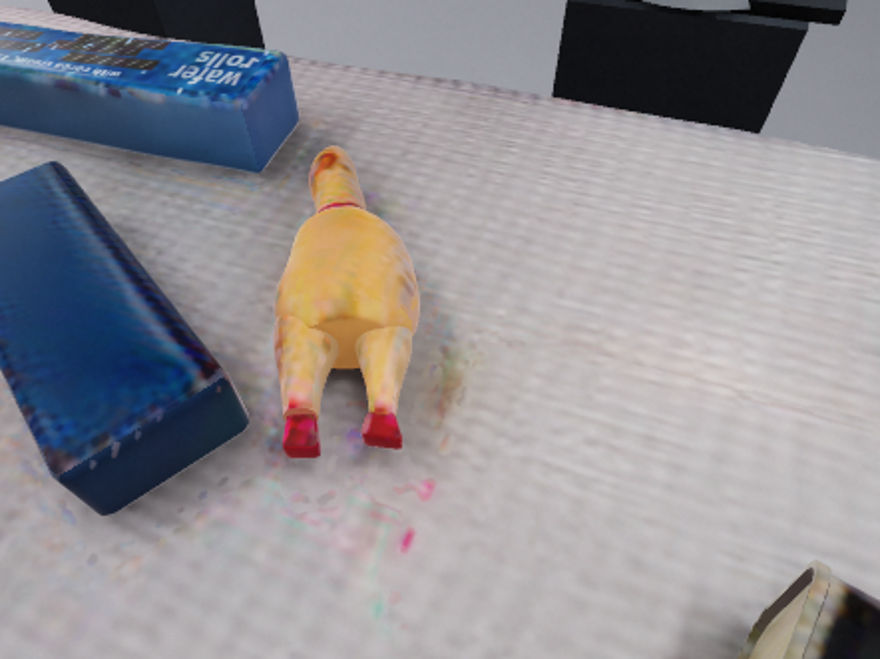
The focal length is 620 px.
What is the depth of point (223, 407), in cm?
20.5
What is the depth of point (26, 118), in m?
0.343
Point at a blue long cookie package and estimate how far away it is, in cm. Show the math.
Pixel: (102, 86)
Opposite edges: (100, 145), (113, 36)
Span in pixels = sqrt((113 - 100)**2 + (145 - 36)**2) = 110 px
True span ~ 5.7 cm
Distance from the camera = focal length * true span / span in pixels = 620 * 5.7 / 110 = 32.1 cm
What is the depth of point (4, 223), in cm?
25.0
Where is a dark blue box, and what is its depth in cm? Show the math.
Pixel: (126, 425)
Opposite edges: (2, 373), (158, 288)
Span in pixels = sqrt((158 - 2)**2 + (373 - 288)**2) = 178 px
True span ~ 5.7 cm
Distance from the camera = focal length * true span / span in pixels = 620 * 5.7 / 178 = 19.9 cm
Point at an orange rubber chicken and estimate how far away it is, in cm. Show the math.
Pixel: (371, 317)
Opposite edges: (274, 301), (420, 301)
Span in pixels = 420 - 274 = 146 px
True span ~ 5.1 cm
Distance from the camera = focal length * true span / span in pixels = 620 * 5.1 / 146 = 21.7 cm
